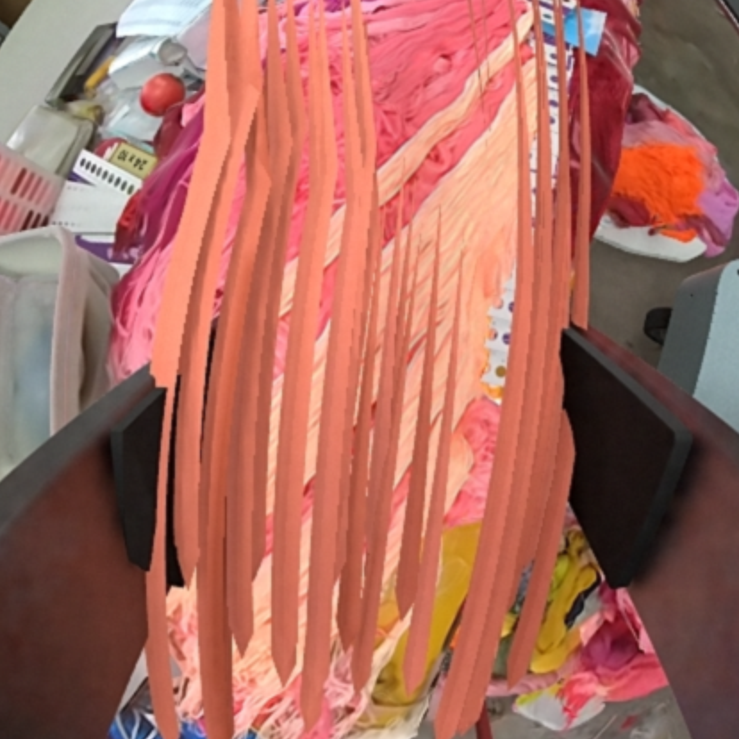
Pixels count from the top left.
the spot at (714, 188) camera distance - 703 millimeters
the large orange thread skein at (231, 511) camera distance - 64 millimeters
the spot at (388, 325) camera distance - 85 millimeters
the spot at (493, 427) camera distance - 339 millimeters
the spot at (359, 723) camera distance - 349 millimeters
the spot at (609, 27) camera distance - 305 millimeters
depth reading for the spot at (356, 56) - 98 millimeters
